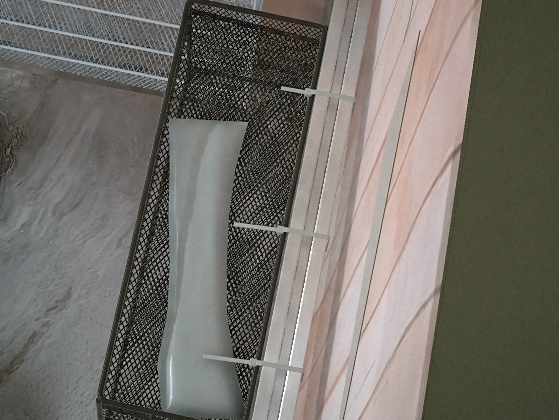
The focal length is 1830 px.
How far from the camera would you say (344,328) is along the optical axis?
1.271 metres

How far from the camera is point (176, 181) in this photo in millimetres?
1404

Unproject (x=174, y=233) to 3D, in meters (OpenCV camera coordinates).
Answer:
(-0.080, 0.018, 1.391)

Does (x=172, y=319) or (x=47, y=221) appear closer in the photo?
(x=172, y=319)

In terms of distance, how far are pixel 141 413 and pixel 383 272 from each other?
1.108 feet

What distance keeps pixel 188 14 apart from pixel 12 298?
1.388ft

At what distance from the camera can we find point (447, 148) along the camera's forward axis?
83.6cm

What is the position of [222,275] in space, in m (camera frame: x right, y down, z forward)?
(-0.043, 0.050, 1.383)

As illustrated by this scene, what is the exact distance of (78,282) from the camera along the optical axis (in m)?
1.747

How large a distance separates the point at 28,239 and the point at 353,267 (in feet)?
1.826

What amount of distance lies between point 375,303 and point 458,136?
280 millimetres

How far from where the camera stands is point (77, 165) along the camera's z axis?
1.782 m

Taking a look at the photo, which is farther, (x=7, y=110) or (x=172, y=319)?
(x=7, y=110)

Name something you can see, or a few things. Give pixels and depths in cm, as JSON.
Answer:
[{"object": "packet", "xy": [209, 160], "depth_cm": 140.6}]

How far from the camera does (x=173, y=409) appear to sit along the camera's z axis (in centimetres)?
134.7

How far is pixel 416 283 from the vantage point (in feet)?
2.795

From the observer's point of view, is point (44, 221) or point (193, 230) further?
point (44, 221)

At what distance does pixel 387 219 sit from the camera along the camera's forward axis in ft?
3.586
